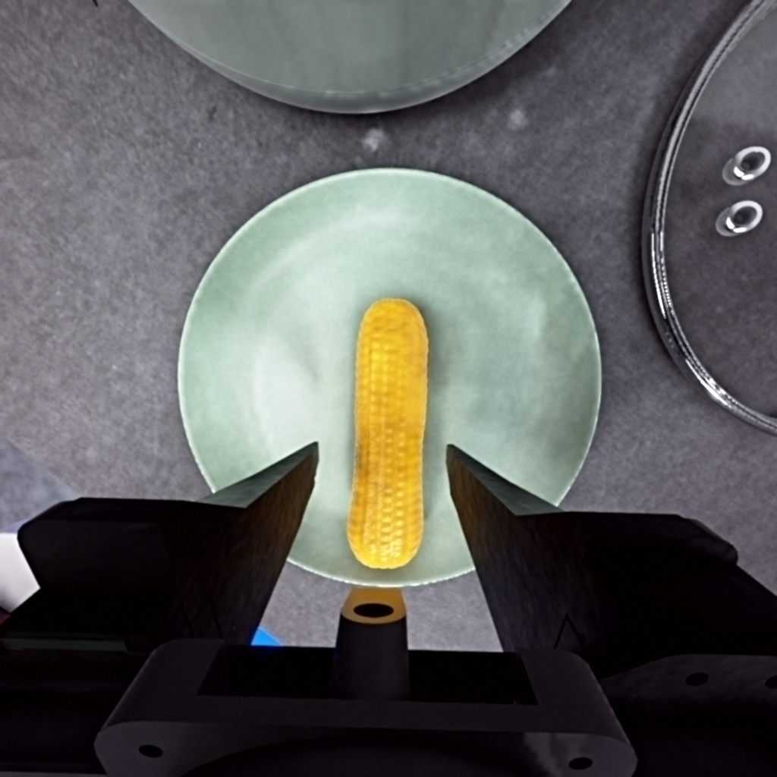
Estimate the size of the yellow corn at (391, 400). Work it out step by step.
Physical size ≈ 12.4 cm
Edges: (382, 568), (397, 299)
Size in the image = √((397 - 382)² + (568 - 299)²) = 269 px
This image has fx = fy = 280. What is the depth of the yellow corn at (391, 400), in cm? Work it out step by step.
Depth = focal length × physical size / size in the image = 280 × 12.4 / 269 = 12.9 cm
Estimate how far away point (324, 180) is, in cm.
12.0
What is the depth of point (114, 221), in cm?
15.1
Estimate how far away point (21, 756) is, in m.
0.044
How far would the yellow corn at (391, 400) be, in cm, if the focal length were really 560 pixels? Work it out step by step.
Depth = focal length × physical size / size in the image = 560 × 12.4 / 269 = 25.8 cm
